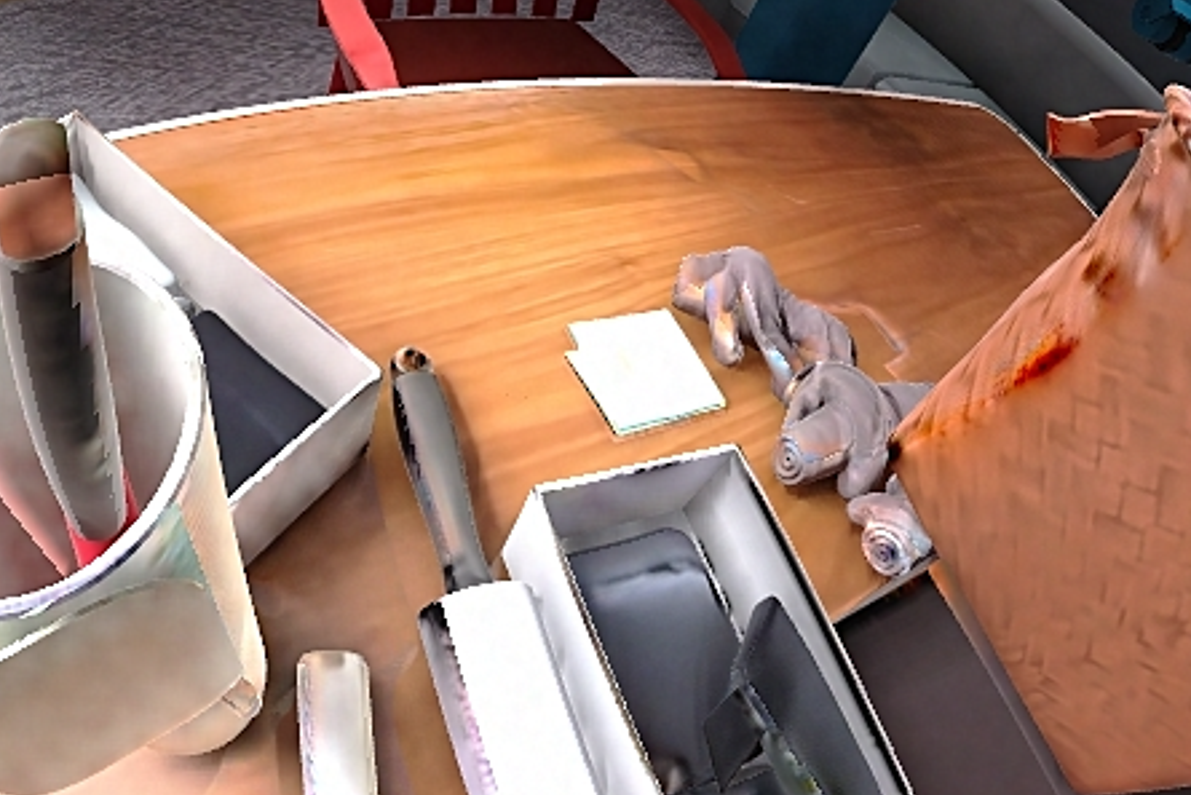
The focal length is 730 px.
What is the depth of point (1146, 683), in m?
0.18
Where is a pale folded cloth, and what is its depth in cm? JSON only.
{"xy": [638, 394], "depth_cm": 35.8}
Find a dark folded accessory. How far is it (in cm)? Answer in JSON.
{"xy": [777, 681], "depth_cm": 24.6}
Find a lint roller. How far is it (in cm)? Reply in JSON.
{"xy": [501, 665], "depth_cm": 22.3}
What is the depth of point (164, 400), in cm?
13.4
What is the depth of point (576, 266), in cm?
40.0
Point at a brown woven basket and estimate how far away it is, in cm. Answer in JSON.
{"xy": [1109, 459], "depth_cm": 18.3}
